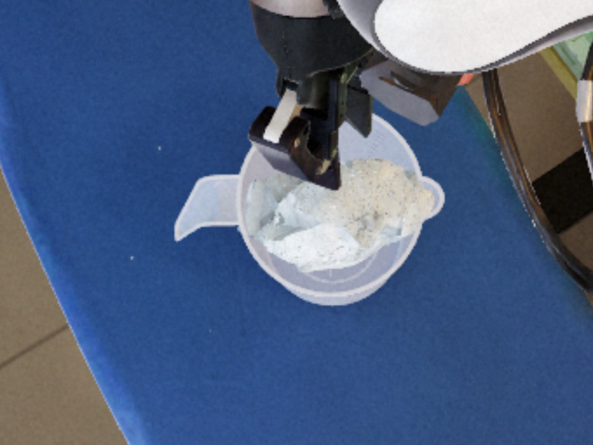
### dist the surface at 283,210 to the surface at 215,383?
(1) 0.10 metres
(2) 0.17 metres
2

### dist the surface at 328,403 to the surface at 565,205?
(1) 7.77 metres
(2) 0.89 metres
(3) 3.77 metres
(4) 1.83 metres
2

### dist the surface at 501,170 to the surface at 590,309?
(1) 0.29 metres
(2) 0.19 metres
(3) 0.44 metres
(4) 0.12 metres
4

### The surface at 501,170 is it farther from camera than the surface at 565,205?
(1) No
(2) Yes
1

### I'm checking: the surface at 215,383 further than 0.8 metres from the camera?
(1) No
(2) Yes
2

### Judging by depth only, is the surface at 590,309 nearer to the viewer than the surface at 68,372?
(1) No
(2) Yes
2

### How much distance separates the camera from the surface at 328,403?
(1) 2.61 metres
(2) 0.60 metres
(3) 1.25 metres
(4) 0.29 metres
3

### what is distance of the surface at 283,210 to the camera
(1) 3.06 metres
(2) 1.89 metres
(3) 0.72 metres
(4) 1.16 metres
4

